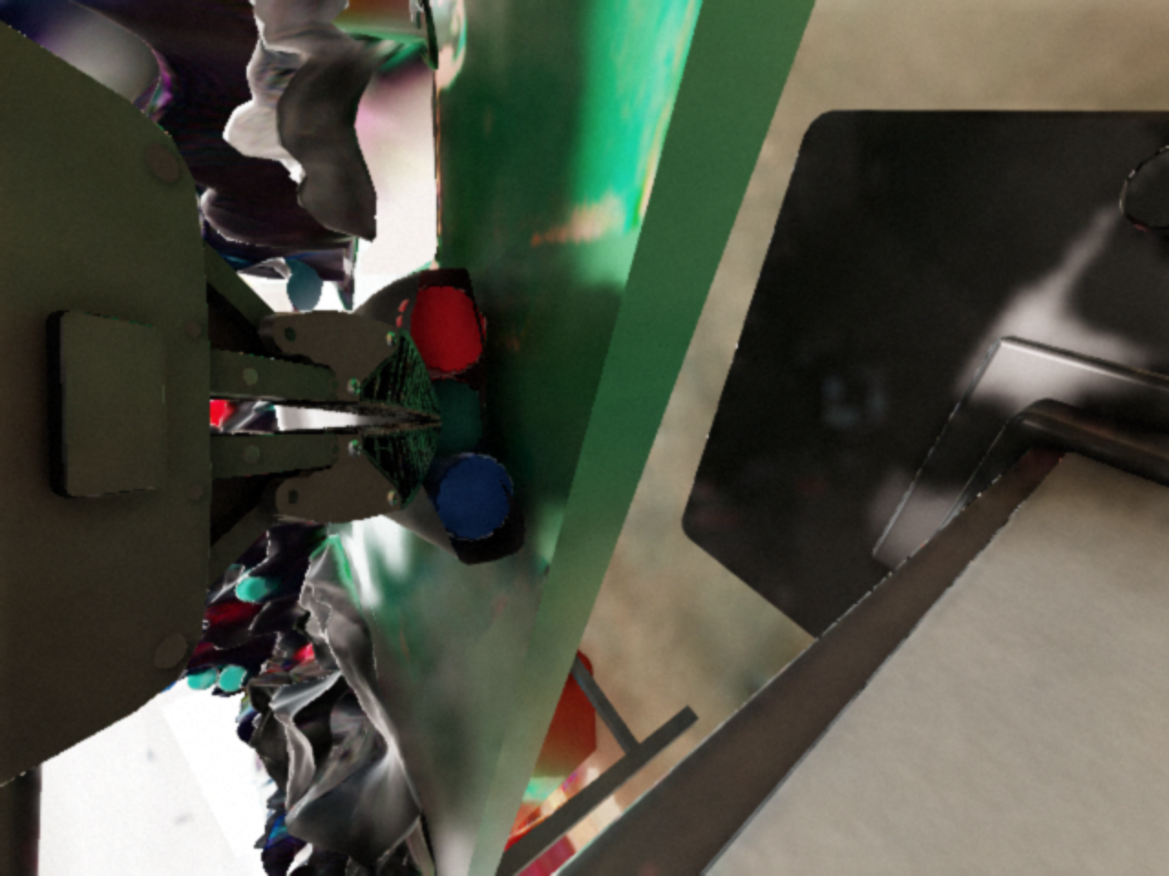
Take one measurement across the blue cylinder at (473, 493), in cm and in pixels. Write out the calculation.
True span ~ 3.8 cm
Opposite edges: (451, 454), (493, 530)
Span in the image = sqrt((493 - 451)**2 + (530 - 454)**2) = 87 px
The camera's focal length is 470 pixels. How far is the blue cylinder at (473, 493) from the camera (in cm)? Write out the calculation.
Distance from the camera = focal length * true span / span in the image = 470 * 3.8 / 87 = 20.5 cm
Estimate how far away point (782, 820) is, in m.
0.094
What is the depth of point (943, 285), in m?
0.443
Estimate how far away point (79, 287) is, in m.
0.055
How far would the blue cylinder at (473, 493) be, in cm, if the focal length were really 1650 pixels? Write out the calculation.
Distance from the camera = focal length * true span / span in the image = 1650 * 3.8 / 87 = 72.1 cm
